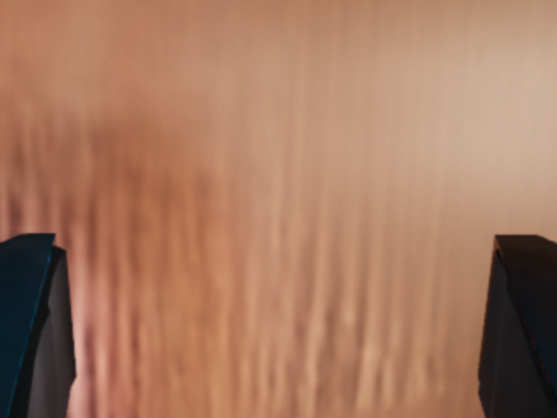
Judging from the image, how far is pixel (6, 81) from pixel (510, 94) in cm? Roughly is fine. -> approx. 9 centimetres
Judging from the image, how far is pixel (174, 211) from pixel (554, 333) in cm? Roughly is fine. -> approx. 9 centimetres
Judging from the image, how far is pixel (451, 417) from pixel (62, 182) in cm? Roughly is fine. -> approx. 9 centimetres
